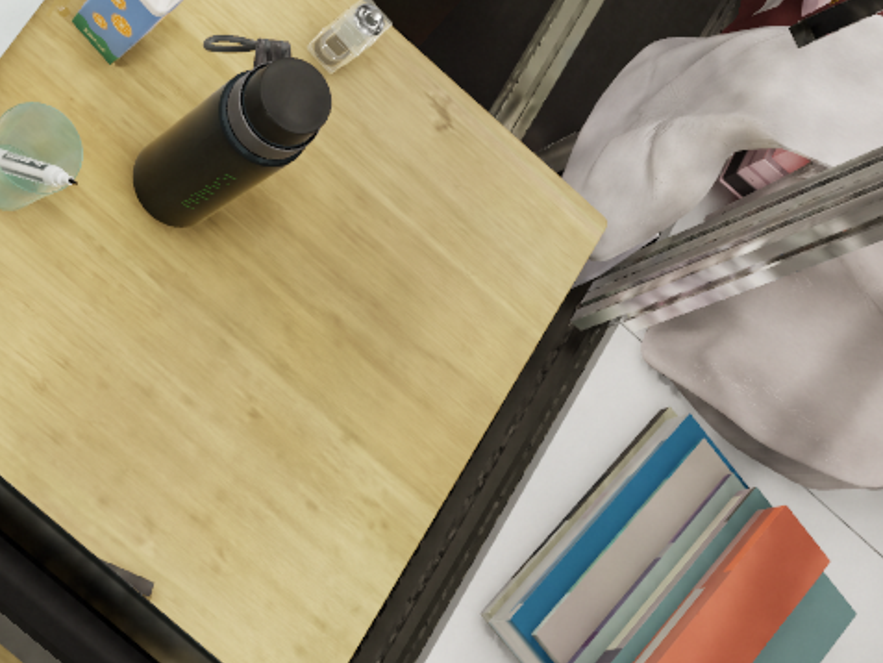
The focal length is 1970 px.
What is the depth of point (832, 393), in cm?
192.1
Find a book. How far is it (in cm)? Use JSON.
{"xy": [767, 595], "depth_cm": 177.6}
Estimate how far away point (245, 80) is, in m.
1.53
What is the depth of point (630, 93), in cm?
204.5
